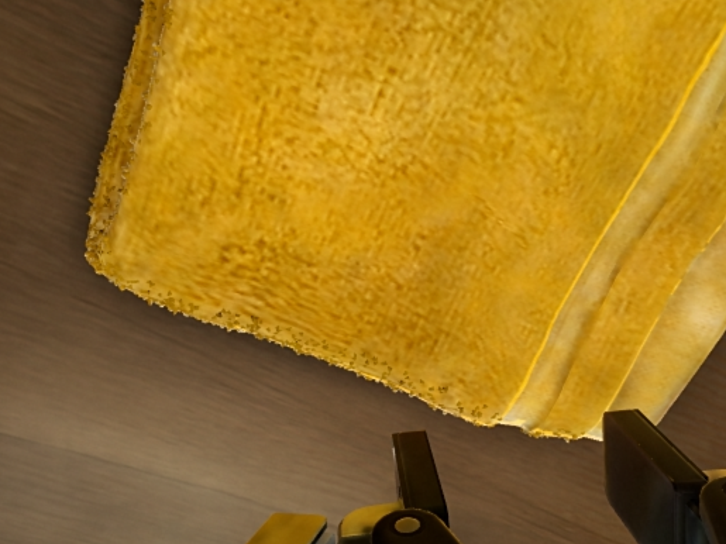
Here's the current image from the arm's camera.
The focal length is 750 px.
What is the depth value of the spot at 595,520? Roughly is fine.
I'd say 27 cm.
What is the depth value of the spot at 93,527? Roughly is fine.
I'd say 26 cm.
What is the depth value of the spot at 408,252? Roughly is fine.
I'd say 21 cm.
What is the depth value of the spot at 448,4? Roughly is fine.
I'd say 18 cm.
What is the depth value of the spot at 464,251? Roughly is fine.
I'd say 20 cm.
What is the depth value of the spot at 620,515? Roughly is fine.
I'd say 16 cm.
